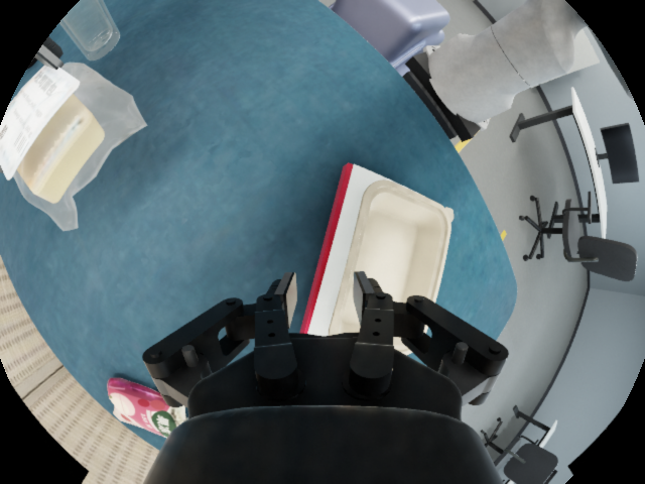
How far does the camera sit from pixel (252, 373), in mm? 64
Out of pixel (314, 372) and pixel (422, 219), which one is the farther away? pixel (422, 219)
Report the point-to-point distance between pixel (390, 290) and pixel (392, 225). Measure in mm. 81
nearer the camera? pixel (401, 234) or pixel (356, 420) pixel (356, 420)
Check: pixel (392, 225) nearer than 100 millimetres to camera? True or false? false
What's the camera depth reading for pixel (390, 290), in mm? 283
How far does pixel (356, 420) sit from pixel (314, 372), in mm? 45
